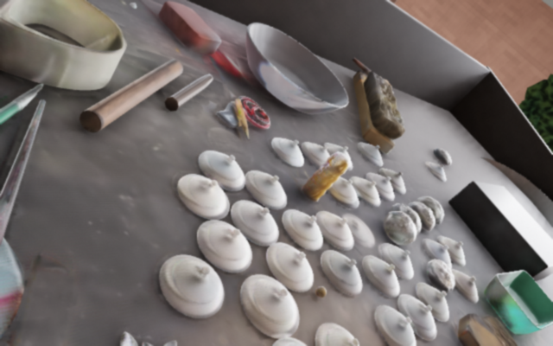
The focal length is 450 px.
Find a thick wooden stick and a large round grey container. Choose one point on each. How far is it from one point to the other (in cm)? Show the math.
Thick wooden stick: pixel (155, 81), depth: about 26.0 cm
Large round grey container: pixel (285, 69), depth: about 43.8 cm
Gap in the image plane: about 9.2 cm
Depth gap = 43.8 - 26.0 = 17.8 cm
Total distance = sqrt(gap in the image plane^2 + depth gap^2) = sqrt(9.2^2 + 17.8^2) = 20.0 cm
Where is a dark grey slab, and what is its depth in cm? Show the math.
Pixel: (481, 208)
Edge pixels: (468, 184), (546, 276)
Apparent size = sqrt((546 - 468)^2 + (276 - 184)^2) = 121 px
True size: about 11.0 cm
Depth = focal length * true size / apparent size = 450 * 11.0 / 121 = 40.9 cm
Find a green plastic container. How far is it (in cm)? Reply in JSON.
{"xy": [518, 299], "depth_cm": 38.3}
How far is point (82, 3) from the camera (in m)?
0.25
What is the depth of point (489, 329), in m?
0.30
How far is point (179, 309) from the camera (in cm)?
17.3
